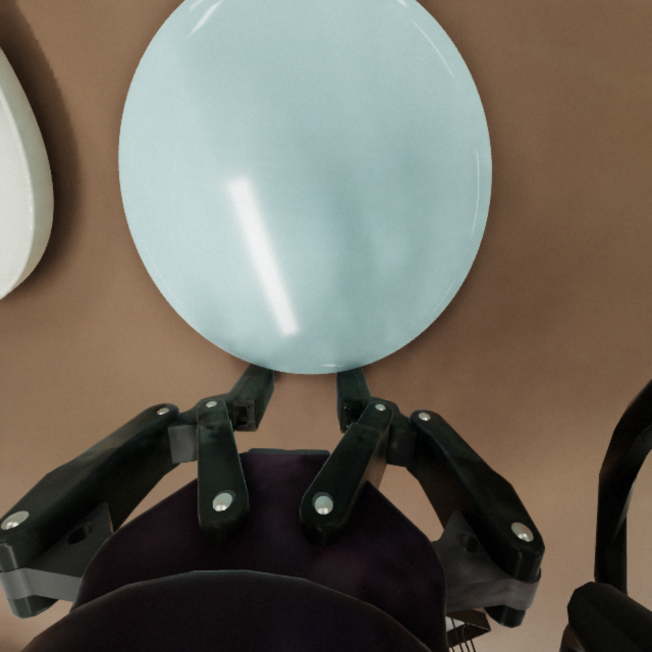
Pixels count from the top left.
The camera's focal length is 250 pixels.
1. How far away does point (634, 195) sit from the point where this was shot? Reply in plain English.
13.1cm, roughly.
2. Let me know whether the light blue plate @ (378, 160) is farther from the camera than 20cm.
no
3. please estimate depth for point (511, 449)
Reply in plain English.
21.3cm, roughly.
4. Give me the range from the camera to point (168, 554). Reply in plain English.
Approximately 5.8cm.
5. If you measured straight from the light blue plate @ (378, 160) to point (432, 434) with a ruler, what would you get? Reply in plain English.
Somewhere around 11.3cm.
